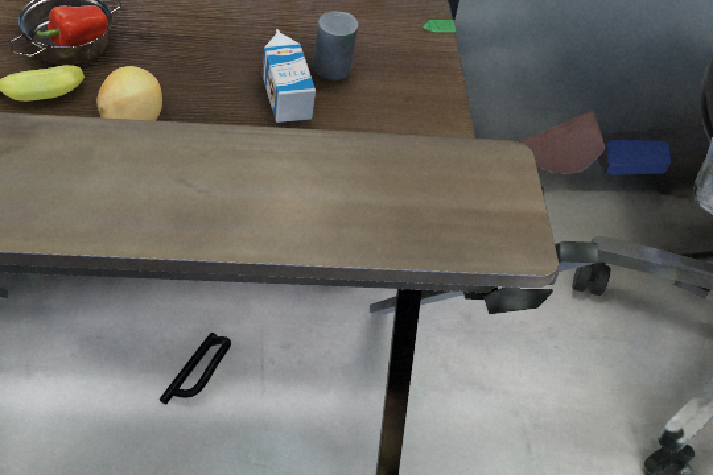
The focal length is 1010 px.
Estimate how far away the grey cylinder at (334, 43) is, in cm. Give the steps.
Actual span ≈ 7.3 cm
Edges: (330, 80), (339, 12)
Span in pixels = √((339 − 330)² + (80 − 12)²) = 69 px
Depth = focal length × actual span / span in pixels = 1010 × 7.3 / 69 = 106.9 cm
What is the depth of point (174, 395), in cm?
162.5
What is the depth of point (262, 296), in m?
1.789
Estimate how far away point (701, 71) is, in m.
2.321
